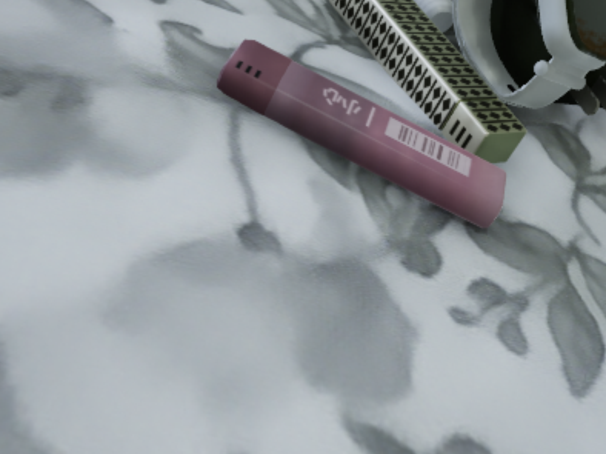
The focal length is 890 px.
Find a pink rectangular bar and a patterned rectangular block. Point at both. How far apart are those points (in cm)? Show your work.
Pink rectangular bar: pixel (397, 150), depth ≈ 22.7 cm
Patterned rectangular block: pixel (466, 117), depth ≈ 25.1 cm
Difference across the image ≈ 2.2 cm
Depth difference = 25.1 - 22.7 = 2.4 cm
Total distance = √(difference across the image² + depth difference²) = √(2.2² + 2.4²) = 3.3 cm
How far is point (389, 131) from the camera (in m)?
0.23
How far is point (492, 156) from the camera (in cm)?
25.8
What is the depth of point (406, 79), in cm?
26.7
